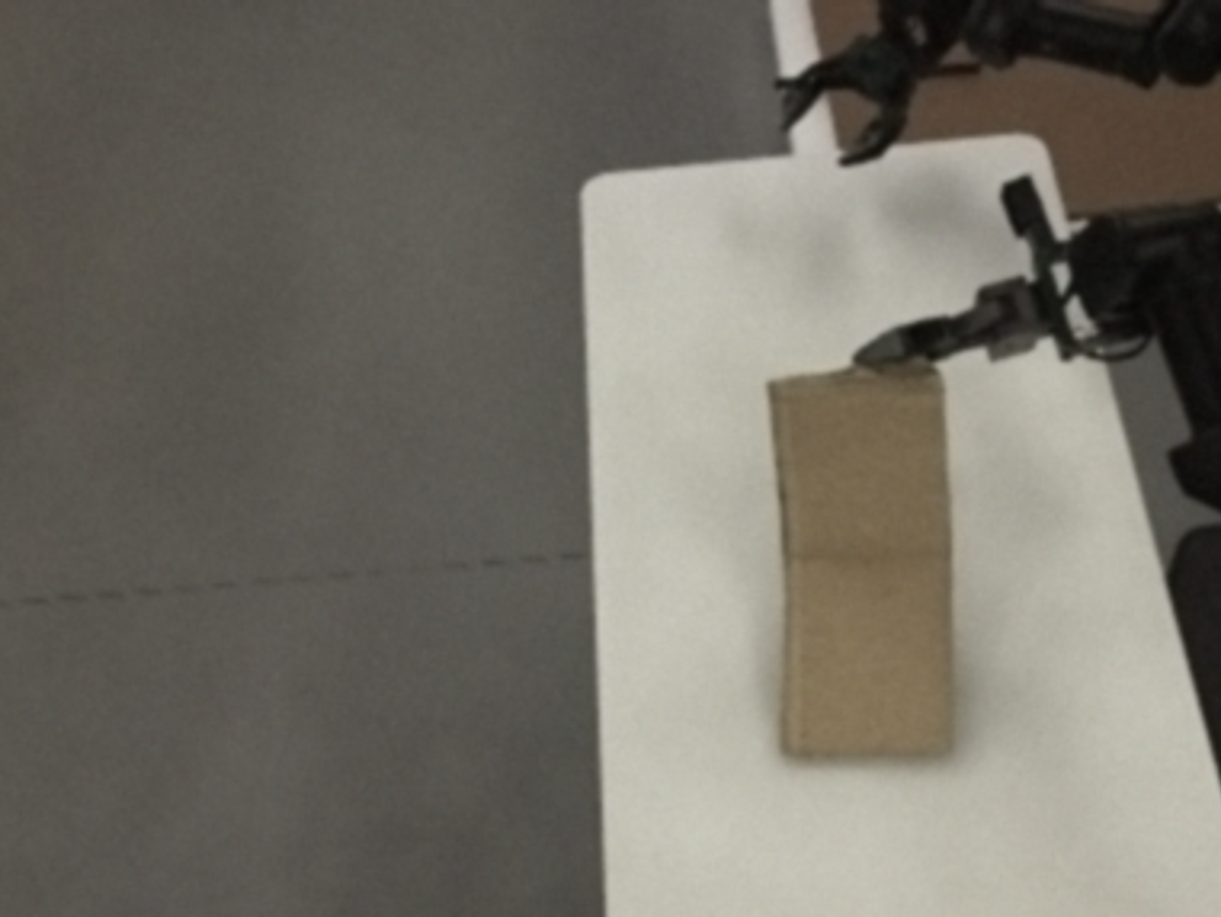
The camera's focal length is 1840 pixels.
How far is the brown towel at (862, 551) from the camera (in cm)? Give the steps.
True size: about 37.6 cm
Opposite edges: (856, 366), (869, 756)
Apparent size = sqrt((869 - 856)^2 + (756 - 366)^2) = 390 px
Depth = focal length * true size / apparent size = 1840 * 37.6 / 390 = 177.4 cm
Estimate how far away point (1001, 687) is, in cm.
184.8
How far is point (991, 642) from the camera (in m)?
1.881
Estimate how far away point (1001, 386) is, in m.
2.097
